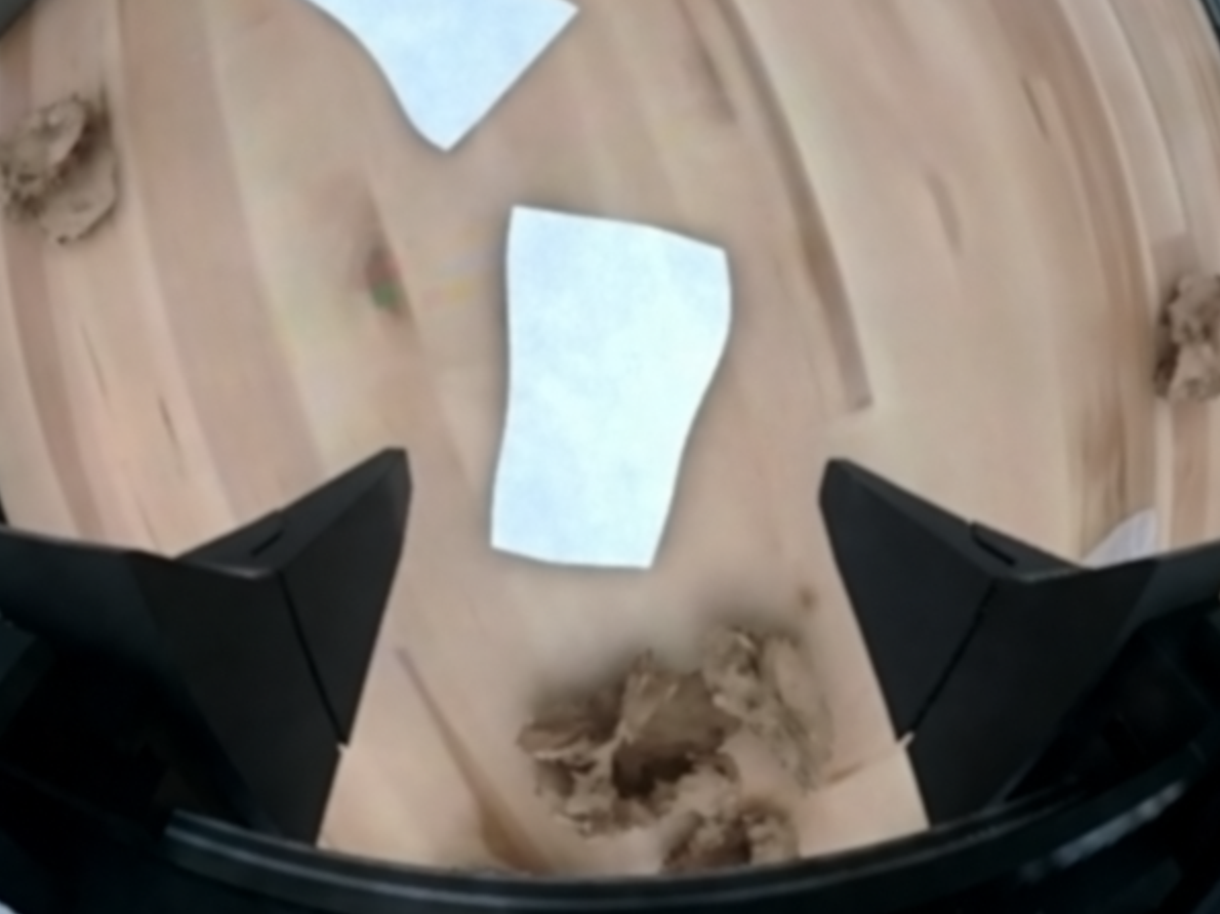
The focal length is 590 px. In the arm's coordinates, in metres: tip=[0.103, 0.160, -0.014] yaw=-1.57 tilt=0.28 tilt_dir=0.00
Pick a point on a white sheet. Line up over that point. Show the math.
White sheet: pixel (581, 472)
Where the gripper would land: (605, 431)
Gap right in the picture ≈ -0.007 m
Gap up in the picture ≈ -0.012 m
Picture right, in the arm's axes = (cos(yaw), sin(yaw)) = (cos(-1.57), sin(-1.57)) = (0.001, -1.000)
Picture up, in the arm's axes = (-sin(yaw), cos(yaw)) = (1.000, 0.001)
Move = gap right × picture right + gap up × picture up = -0.007 × (0.001, -1.000) + (-0.012) × (1.000, 0.001) = (-0.012, 0.007) m
Goal = tip + move = (0.103, 0.160) + (-0.012, 0.007) = (0.091, 0.167) m
Distance to move = √((-0.012)² + 0.007²) = 0.014 m
Lined up before the move (within 0.02 m)? 0.014 < 0.02, so yes
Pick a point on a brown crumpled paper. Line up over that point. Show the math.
Brown crumpled paper: pixel (1218, 328)
Where the gripper would land: (605, 431)
Gap right in the picture ≈ 0.261 m
Gap up in the picture ≈ 0.053 m
Picture right, in the arm's axes = (cos(yaw), sin(yaw)) = (cos(-1.57), sin(-1.57)) = (0.001, -1.000)
Picture up, in the arm's axes = (-sin(yaw), cos(yaw)) = (1.000, 0.001)
Move = gap right × picture right + gap up × picture up = 0.261 × (0.001, -1.000) + 0.053 × (1.000, 0.001) = (0.053, -0.261) m
Goal = tip + move = (0.103, 0.160) + (0.053, -0.261) = (0.156, -0.101) m
Distance to move = √(0.053² + (-0.261)²) = 0.266 m
Lined up before the move (within 0.02 m)? 0.266 ≥ 0.02, so no
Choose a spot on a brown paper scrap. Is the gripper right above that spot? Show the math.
Brown paper scrap: pixel (58, 142)
Where the gripper would land: (605, 431)
Gap right in the picture ≈ -0.195 m
Gap up in the picture ≈ 0.102 m
Picture right, in the arm's axes = (cos(yaw), sin(yaw)) = (cos(-1.57), sin(-1.57)) = (0.001, -1.000)
Picture up, in the arm's axes = (-sin(yaw), cos(yaw)) = (1.000, 0.001)
Move = gap right × picture right + gap up × picture up = -0.195 × (0.001, -1.000) + 0.102 × (1.000, 0.001) = (0.102, 0.195) m
Goal = tip + move = (0.103, 0.160) + (0.102, 0.195) = (0.205, 0.355) m
Distance to move = √(0.102² + 0.195²) = 0.220 m
Lined up (within 0.02 m)? 0.220 ≥ 0.02, so no
